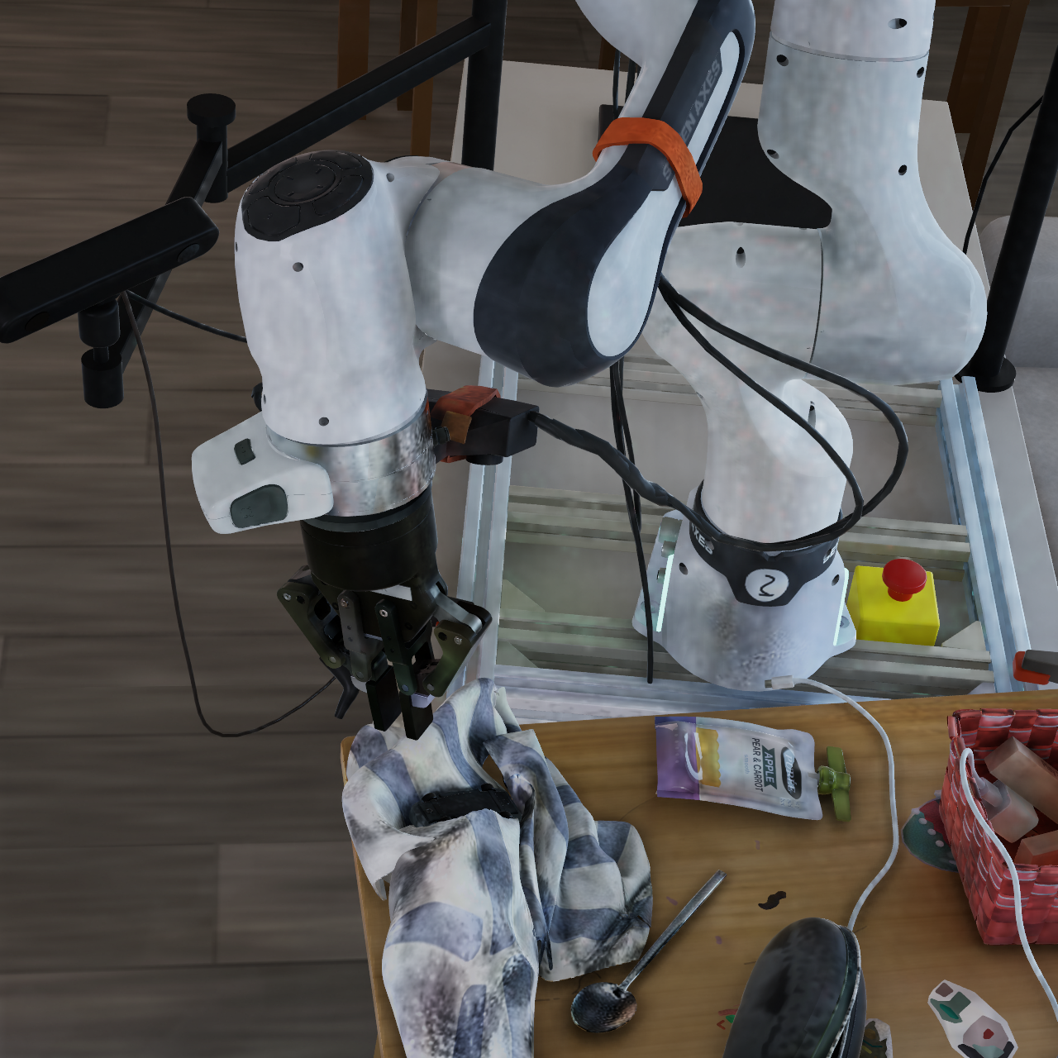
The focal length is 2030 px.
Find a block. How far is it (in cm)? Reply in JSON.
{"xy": [1030, 774], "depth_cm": 130.2}
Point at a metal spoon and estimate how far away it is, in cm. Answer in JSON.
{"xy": [604, 998], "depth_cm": 120.2}
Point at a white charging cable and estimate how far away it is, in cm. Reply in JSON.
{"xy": [789, 679], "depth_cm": 141.5}
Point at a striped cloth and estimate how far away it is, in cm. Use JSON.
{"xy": [474, 869], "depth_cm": 118.7}
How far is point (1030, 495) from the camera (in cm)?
196.6
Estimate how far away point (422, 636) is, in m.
1.18
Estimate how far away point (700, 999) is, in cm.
120.9
